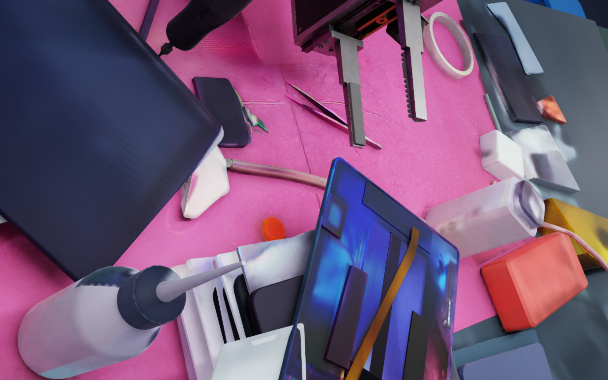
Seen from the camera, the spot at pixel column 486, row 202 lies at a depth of 61.9 cm.
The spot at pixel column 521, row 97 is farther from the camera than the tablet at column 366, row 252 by 46.1 cm.
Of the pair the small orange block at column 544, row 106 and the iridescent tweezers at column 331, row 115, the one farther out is the small orange block.
